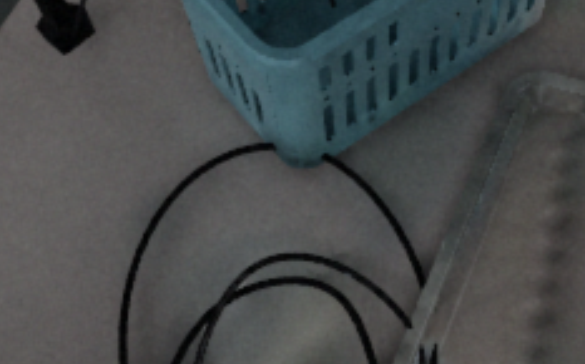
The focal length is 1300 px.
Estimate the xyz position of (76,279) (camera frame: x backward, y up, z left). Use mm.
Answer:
(-926, -69, 153)

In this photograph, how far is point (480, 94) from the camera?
980 mm

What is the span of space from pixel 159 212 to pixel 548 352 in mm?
289

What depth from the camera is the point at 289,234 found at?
0.930 m

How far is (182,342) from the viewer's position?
2.841ft

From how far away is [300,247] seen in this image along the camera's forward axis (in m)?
0.924

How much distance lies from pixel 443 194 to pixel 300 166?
0.351 ft

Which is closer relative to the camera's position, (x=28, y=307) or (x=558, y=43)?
(x=28, y=307)

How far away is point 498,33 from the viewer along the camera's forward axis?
98.2cm

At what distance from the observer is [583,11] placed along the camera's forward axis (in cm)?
101.4

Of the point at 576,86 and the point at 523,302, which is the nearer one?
the point at 523,302

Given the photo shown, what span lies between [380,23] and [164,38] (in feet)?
0.850

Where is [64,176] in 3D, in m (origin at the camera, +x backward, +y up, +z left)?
(-0.974, 0.004, 0.170)

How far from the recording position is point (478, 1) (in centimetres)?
92.3

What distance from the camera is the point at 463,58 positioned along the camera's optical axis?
3.204ft

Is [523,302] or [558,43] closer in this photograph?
[523,302]

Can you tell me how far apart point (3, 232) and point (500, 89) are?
38.4 cm
